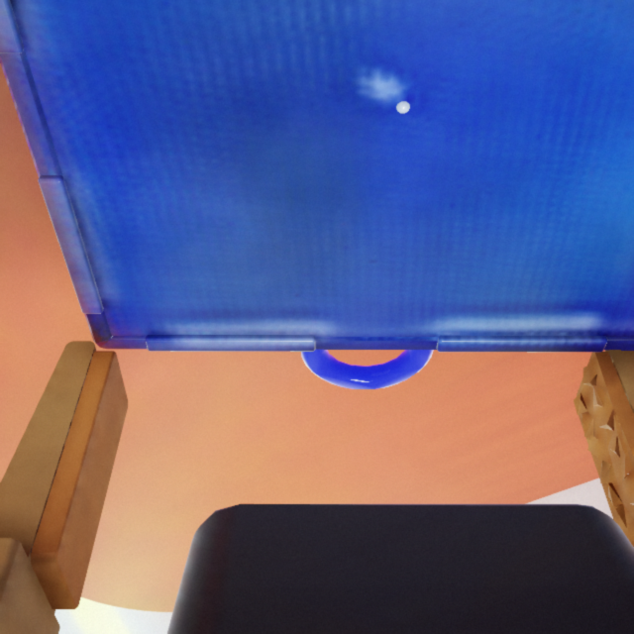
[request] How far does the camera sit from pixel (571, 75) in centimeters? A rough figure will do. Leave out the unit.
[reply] 7
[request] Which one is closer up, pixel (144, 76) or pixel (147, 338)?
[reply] pixel (144, 76)
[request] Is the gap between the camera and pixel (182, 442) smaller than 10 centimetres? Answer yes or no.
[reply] No.
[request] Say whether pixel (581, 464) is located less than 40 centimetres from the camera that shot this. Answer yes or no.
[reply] Yes.
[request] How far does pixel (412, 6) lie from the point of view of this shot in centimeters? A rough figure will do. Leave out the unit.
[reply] 7
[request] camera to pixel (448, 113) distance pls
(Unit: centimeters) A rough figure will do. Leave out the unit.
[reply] 7
